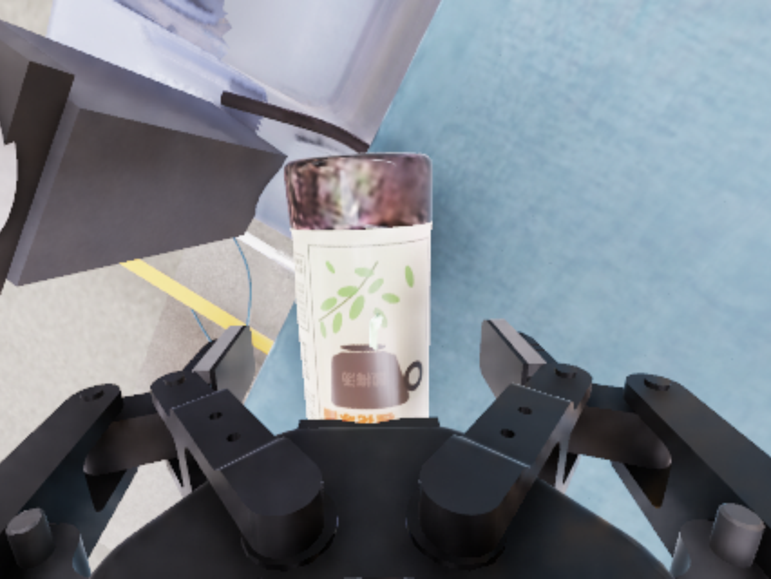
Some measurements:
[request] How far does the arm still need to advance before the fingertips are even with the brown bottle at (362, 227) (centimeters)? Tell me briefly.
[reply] Roughly 1.3 centimeters.
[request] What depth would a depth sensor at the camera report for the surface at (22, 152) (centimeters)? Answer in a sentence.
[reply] The camera is 23.7 centimeters from the surface at (22, 152).
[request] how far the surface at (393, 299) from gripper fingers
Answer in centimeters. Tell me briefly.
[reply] About 2.3 centimeters straight-line.
